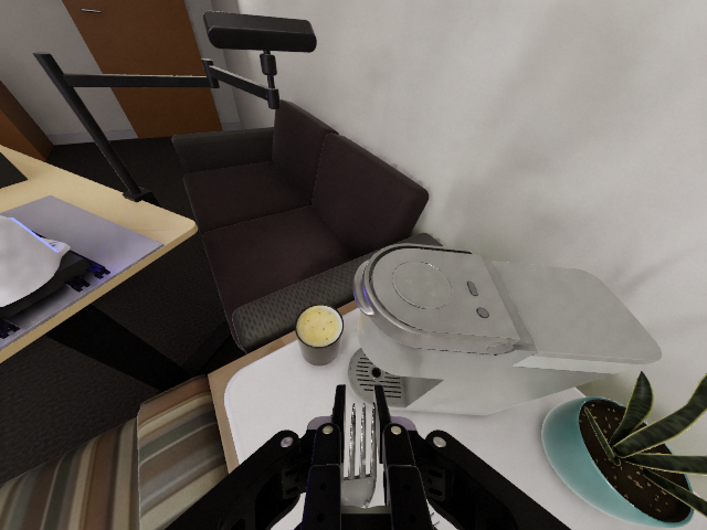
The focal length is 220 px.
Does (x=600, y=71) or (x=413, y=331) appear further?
(x=600, y=71)

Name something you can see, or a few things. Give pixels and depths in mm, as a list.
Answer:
- gray coffee maker [403,305]: 199 mm
- water tank lid [578,319]: 220 mm
- dark brown tapered cup [316,327]: 402 mm
- coffee maker water tank [568,363]: 212 mm
- plant [607,447]: 298 mm
- fork [363,494]: 133 mm

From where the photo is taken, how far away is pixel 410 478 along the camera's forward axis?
0.258 feet

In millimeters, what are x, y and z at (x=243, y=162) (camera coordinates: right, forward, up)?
(-759, 1538, 706)

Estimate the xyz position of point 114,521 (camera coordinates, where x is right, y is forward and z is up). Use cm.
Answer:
(-48.3, 44.9, -51.8)

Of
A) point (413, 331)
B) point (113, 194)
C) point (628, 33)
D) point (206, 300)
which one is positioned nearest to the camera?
point (413, 331)

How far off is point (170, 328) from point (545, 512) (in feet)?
4.812

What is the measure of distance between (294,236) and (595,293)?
0.982m

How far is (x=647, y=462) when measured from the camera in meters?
0.283

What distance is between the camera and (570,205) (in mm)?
524

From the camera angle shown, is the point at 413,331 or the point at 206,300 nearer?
the point at 413,331

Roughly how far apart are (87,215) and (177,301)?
81.0 cm

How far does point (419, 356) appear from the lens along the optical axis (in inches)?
8.39

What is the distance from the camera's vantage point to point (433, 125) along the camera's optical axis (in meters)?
0.737

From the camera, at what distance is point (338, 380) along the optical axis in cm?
43.2

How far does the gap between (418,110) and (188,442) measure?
1057mm

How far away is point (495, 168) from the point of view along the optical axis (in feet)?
2.063

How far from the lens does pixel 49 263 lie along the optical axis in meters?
0.389
